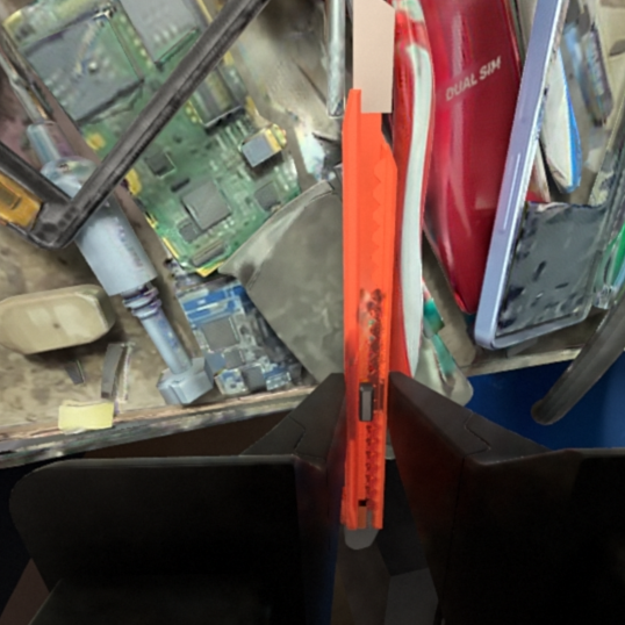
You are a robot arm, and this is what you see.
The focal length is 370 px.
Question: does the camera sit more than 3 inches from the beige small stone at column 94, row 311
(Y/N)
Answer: Y

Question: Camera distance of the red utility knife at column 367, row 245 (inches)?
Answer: Close to 3.6 inches.

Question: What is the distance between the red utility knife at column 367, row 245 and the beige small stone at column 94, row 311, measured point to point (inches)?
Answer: Roughly 3.6 inches in a straight line.

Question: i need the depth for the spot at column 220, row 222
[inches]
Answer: 5.1 inches from the camera.

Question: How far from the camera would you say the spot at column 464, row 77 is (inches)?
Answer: About 4.5 inches.

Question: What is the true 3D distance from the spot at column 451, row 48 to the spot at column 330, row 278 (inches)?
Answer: Close to 2.8 inches.

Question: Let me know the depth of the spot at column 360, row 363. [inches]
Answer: Approximately 4.0 inches.

